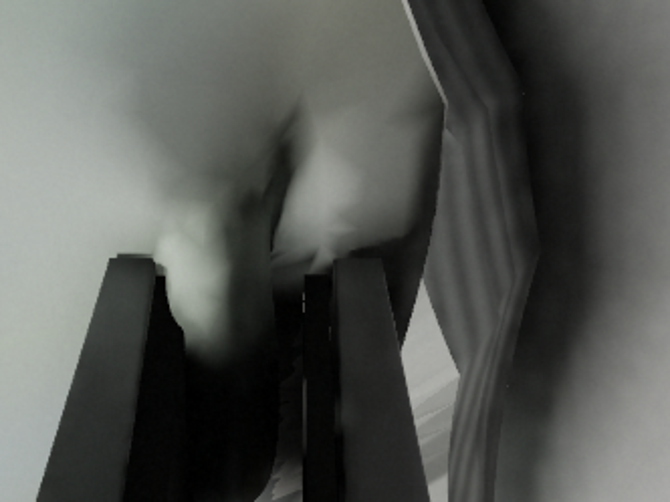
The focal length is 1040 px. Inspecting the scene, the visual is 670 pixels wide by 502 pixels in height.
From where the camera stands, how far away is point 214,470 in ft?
0.287

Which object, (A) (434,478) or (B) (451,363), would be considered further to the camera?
(A) (434,478)

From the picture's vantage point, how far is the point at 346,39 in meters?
0.086

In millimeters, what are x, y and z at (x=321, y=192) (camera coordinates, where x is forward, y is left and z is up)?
(91, 1, 5)

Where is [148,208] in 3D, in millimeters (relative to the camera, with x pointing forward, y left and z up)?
(86, 15, 4)

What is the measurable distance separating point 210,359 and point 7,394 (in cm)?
3.1

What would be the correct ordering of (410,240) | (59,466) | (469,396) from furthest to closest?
(469,396)
(410,240)
(59,466)

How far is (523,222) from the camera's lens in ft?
1.013

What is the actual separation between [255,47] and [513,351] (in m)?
0.265

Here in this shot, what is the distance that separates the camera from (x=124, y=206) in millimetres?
86

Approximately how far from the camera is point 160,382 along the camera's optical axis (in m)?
0.079

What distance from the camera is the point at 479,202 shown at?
0.913 feet

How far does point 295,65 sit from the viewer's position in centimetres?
8.6

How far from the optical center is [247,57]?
8.4 centimetres

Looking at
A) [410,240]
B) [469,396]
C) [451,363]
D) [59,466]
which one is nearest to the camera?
[59,466]

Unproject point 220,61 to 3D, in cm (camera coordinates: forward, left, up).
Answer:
(8.3, 0.9, 1.5)

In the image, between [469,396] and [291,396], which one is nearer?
[291,396]

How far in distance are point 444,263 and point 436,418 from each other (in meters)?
0.041

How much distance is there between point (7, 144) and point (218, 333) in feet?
0.078

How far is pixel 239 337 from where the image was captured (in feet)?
0.274

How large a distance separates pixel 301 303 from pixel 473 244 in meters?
0.179

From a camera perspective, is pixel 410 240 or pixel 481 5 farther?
pixel 481 5

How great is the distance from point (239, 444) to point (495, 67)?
8.80 inches
